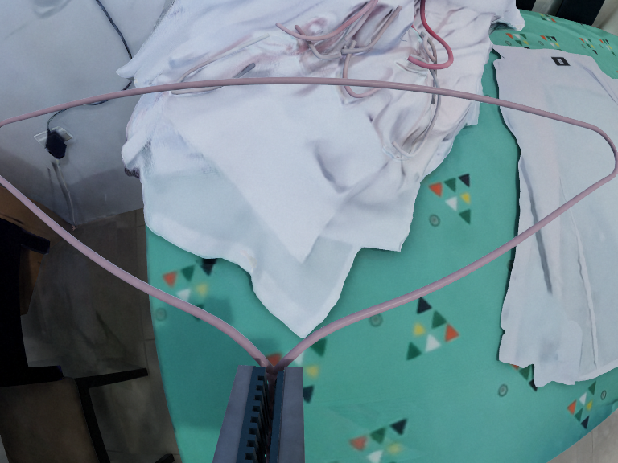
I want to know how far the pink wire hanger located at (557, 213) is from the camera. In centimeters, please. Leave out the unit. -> 11.9
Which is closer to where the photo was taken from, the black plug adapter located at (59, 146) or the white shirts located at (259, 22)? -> white shirts
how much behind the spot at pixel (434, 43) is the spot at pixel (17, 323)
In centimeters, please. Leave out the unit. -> 23.7
